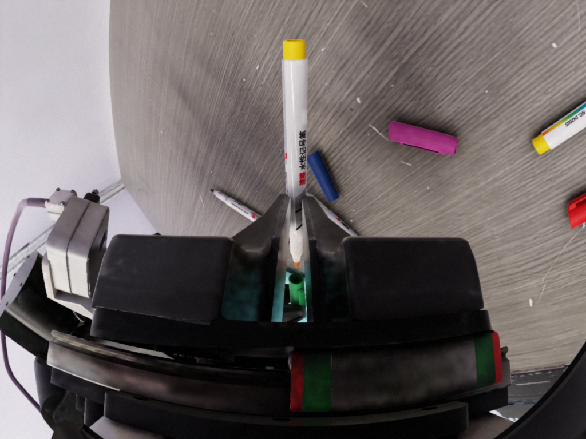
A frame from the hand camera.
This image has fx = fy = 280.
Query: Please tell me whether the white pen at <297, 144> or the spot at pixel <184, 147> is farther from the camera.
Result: the spot at pixel <184, 147>
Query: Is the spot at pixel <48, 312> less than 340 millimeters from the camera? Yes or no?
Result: yes
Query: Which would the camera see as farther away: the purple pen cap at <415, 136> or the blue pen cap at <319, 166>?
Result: the blue pen cap
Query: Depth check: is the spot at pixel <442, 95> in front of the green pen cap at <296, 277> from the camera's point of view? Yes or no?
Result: yes
